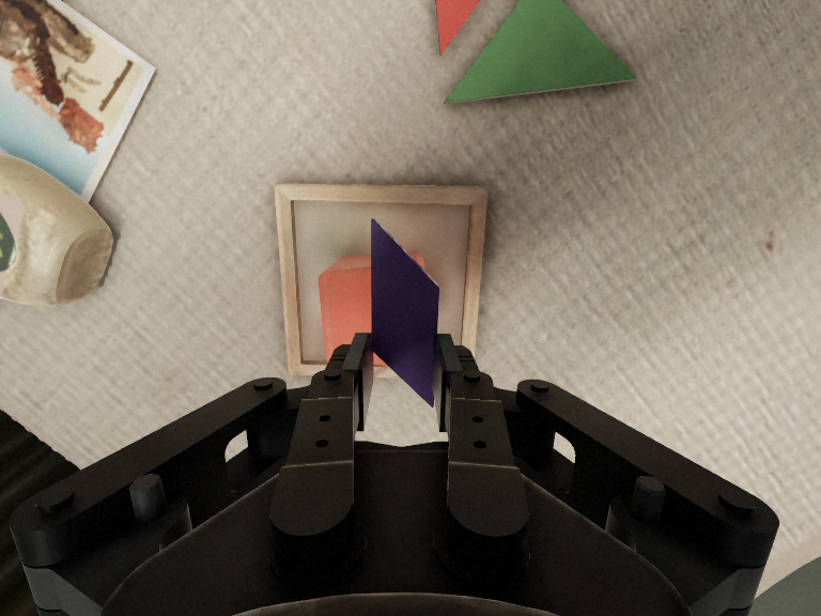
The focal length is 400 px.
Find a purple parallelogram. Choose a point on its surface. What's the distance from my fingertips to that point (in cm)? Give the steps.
Where the fingertips would meet: at (402, 362), depth ≈ 15.6 cm
Purple parallelogram: at (396, 299), depth ≈ 15.0 cm
Ahead = object depth − fingertip depth = 15.0 − 15.6 = -0.6 cm
Right of the fingertips ≈ -0.2 cm
Down from the fingertips ≈ -2.4 cm
Straight-line distance = √(ahead² + right² + down²) = √((-0.6)² + (-0.2)² + (-2.4)²) = 2.5 cm
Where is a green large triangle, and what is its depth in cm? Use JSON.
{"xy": [560, 49], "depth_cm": 20.7}
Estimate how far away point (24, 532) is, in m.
0.063
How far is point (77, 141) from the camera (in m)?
0.227
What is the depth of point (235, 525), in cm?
6.6
